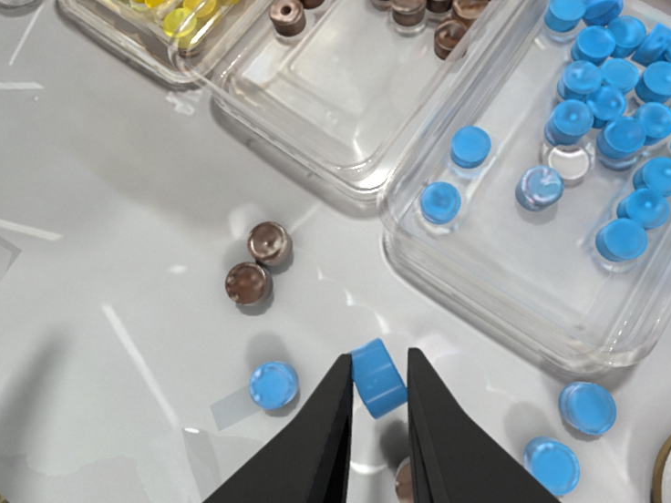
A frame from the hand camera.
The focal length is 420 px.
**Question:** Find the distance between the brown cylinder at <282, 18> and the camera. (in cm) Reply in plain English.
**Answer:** The brown cylinder at <282, 18> lies at roughly 22.3 cm from the camera.

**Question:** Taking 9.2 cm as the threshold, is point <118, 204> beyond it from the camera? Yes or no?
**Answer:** Yes.

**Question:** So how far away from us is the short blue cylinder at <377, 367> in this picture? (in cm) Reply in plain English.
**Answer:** The depth of the short blue cylinder at <377, 367> is 10.9 cm.

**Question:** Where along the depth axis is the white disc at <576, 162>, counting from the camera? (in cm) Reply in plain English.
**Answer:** The white disc at <576, 162> appears at a camera distance of 18.7 cm.

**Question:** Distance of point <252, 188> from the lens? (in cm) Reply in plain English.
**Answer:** Point <252, 188> has a depth from the camera of 21.9 cm.

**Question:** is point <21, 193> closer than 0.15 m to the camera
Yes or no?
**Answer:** No.

